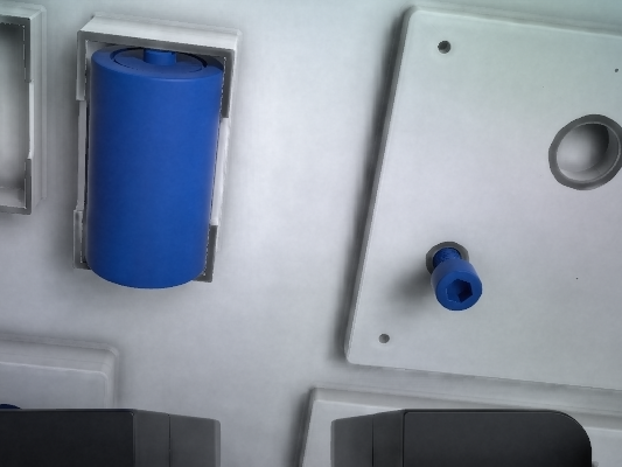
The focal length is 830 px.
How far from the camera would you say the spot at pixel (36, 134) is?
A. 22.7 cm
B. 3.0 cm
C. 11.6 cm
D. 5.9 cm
A
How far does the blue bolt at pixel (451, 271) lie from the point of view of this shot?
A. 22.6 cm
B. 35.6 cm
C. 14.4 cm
A
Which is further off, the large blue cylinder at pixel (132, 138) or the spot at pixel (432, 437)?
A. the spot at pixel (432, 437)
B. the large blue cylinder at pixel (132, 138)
B
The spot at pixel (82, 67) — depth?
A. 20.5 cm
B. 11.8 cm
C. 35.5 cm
A
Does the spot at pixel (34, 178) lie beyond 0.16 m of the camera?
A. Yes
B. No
A
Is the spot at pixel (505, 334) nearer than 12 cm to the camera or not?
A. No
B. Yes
A
